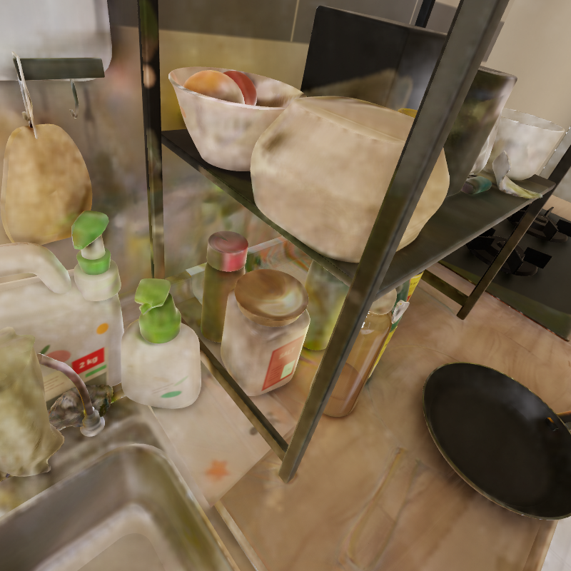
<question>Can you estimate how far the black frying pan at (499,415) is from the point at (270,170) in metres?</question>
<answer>0.534 metres.</answer>
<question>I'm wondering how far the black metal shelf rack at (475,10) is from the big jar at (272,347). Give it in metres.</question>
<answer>0.380 metres.</answer>
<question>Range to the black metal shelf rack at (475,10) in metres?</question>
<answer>0.148 metres.</answer>
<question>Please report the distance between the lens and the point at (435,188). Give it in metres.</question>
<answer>0.286 metres.</answer>
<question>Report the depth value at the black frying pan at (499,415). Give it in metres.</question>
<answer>0.579 metres.</answer>
